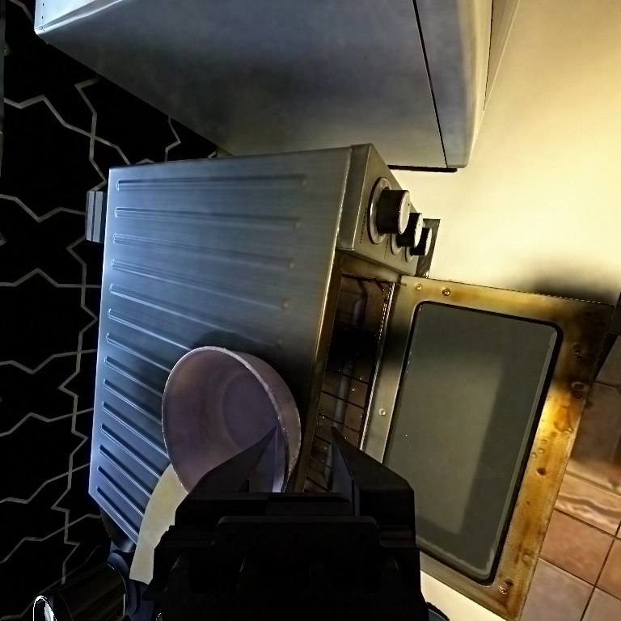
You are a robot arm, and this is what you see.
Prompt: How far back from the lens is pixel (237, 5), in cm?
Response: 18.9 centimeters

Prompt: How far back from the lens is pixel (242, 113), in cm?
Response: 34.5 centimeters

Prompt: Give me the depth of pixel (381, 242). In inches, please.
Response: 8.9 inches

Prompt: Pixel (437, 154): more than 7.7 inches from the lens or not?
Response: yep

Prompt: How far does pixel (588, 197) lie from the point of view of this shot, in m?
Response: 0.310 meters

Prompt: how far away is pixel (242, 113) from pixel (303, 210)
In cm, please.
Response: 23.9 centimeters

